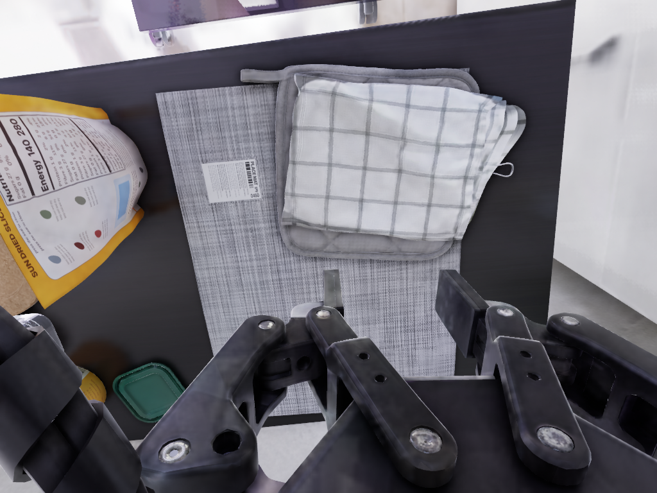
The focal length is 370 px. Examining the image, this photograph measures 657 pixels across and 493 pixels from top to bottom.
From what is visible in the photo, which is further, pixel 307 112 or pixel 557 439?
pixel 307 112

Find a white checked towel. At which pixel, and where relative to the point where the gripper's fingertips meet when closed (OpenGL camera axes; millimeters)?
(360,138), offset (7, 134, -219)

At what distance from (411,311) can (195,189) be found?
30.7cm

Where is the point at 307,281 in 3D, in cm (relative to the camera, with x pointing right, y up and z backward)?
(-2.7, -4.4, -46.4)

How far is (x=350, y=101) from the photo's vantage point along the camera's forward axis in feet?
1.24

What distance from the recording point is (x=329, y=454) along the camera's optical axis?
74mm

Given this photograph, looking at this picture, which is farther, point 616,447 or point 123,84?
point 123,84

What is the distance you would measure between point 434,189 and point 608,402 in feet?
1.07

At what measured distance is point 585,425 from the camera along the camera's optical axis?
0.08 metres

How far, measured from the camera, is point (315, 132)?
387mm

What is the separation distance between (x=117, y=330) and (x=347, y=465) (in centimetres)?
50.8

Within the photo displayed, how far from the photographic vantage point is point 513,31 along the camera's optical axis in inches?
14.66

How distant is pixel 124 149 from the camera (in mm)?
370

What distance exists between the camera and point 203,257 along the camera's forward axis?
451 millimetres

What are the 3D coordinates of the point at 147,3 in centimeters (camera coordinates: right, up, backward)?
(-44.1, 59.3, -89.8)

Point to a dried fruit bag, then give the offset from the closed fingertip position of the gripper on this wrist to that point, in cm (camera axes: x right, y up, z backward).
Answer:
[54,206], offset (-24.1, 5.0, -11.6)

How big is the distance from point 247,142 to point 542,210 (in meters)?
0.35

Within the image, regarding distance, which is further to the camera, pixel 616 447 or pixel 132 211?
pixel 132 211

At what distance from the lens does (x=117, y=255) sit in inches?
17.75

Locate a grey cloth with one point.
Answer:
[383,247]
